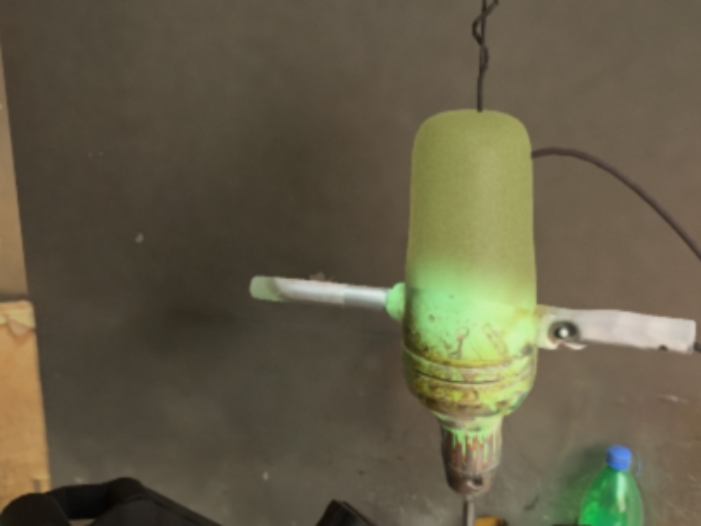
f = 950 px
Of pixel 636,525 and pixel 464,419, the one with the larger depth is pixel 636,525.
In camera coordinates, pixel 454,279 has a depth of 832 mm.
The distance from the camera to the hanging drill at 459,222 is 819 mm.
